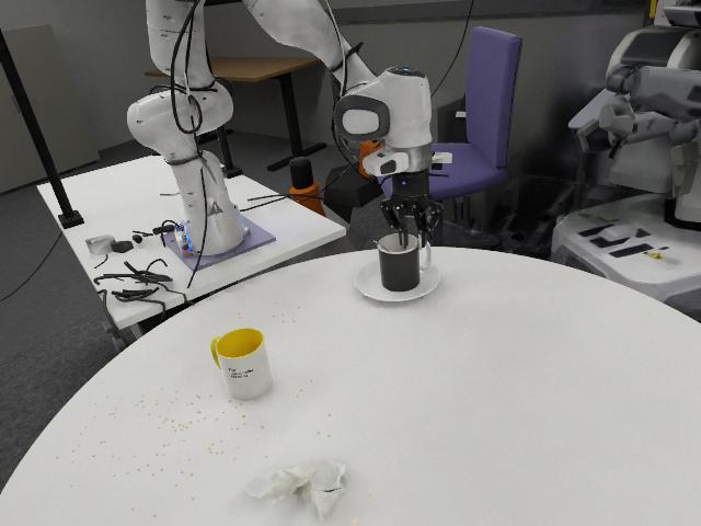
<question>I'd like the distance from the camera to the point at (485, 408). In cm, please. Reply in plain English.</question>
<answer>The camera sees the point at (485, 408) at a depth of 79.7 centimetres.</answer>
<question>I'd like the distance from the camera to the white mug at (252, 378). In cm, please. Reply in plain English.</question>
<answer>The camera sees the white mug at (252, 378) at a depth of 84.3 centimetres.</answer>
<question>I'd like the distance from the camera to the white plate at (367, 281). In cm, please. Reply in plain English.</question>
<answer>The camera sees the white plate at (367, 281) at a depth of 115.1 centimetres.</answer>
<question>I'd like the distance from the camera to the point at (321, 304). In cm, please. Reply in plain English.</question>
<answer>The camera sees the point at (321, 304) at a depth of 110.2 centimetres.</answer>
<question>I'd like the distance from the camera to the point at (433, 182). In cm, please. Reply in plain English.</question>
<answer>The camera sees the point at (433, 182) at a depth of 203.4 centimetres.</answer>
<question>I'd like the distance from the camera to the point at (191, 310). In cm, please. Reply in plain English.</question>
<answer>The camera sees the point at (191, 310) at a depth of 113.5 centimetres.</answer>
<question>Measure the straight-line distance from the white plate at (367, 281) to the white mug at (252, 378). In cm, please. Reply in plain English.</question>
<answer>The actual distance between the white plate at (367, 281) and the white mug at (252, 378) is close to 39.8 centimetres.</answer>
